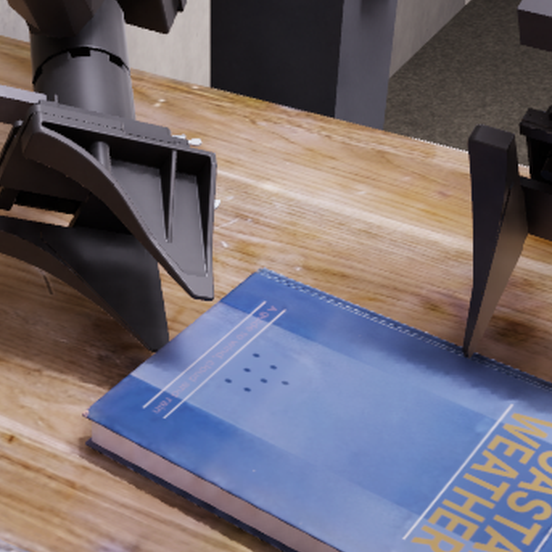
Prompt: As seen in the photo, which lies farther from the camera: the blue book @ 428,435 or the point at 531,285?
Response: The point at 531,285.

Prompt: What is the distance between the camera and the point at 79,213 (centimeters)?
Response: 63.6 cm.

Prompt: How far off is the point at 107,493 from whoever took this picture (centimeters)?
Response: 55.6 cm.

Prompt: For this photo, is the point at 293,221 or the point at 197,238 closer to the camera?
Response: The point at 197,238.

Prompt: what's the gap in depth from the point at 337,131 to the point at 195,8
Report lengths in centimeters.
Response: 111.0 cm.

